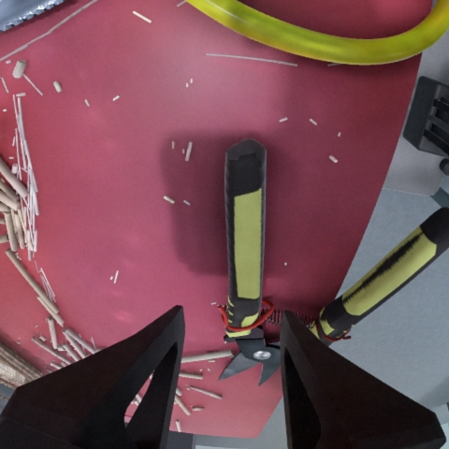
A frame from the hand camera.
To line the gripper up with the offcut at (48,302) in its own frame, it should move 13.8 cm left and 3.7 cm down.
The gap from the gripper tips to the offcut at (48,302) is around 14.9 cm.
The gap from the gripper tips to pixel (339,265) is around 6.5 cm.
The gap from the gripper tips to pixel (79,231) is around 9.2 cm.
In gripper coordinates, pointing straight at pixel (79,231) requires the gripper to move up.
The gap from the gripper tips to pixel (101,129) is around 9.4 cm.
